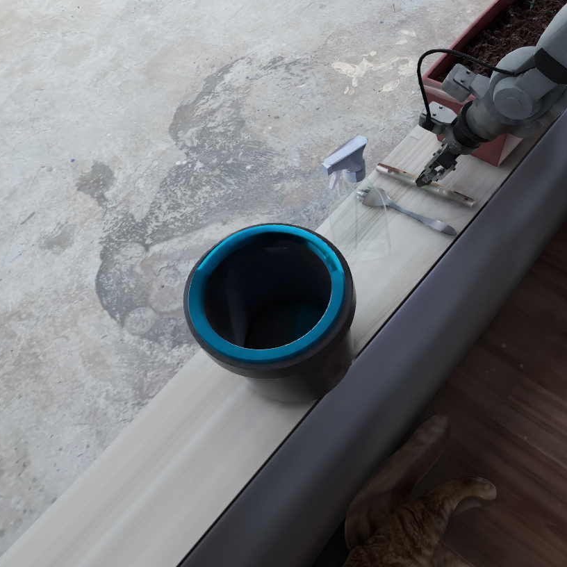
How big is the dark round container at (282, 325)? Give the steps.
True size: about 27.4 cm
Edge pixels: (204, 253), (352, 358)
Size in pixels = sqrt((352 - 204)^2 + (358 - 253)^2) = 181 px
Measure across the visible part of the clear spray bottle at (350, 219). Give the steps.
True size: about 9.1 cm
Edge pixels: (330, 222), (386, 214)
Size in pixels = sqrt((386 - 330)^2 + (222 - 214)^2) = 57 px
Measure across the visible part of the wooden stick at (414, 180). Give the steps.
True size: about 19.3 cm
Edge pixels: (376, 166), (475, 204)
Size in pixels = sqrt((475 - 376)^2 + (204 - 166)^2) = 106 px
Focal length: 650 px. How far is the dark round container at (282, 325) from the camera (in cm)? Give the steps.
Depth = focal length * true size / size in pixels = 650 * 27.4 / 181 = 98.4 cm
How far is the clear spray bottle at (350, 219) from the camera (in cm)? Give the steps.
Depth = focal length * true size / size in pixels = 650 * 9.1 / 57 = 103.8 cm
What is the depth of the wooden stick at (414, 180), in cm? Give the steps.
Depth = focal length * true size / size in pixels = 650 * 19.3 / 106 = 118.3 cm
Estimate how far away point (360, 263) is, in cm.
112.2
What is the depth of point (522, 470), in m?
1.336
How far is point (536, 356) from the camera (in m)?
1.479
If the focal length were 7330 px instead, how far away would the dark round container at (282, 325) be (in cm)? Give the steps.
Depth = focal length * true size / size in pixels = 7330 * 27.4 / 181 = 1109.6 cm
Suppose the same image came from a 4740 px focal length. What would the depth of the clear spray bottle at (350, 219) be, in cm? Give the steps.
Depth = focal length * true size / size in pixels = 4740 * 9.1 / 57 = 756.7 cm
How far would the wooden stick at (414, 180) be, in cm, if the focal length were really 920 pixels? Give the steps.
Depth = focal length * true size / size in pixels = 920 * 19.3 / 106 = 167.5 cm
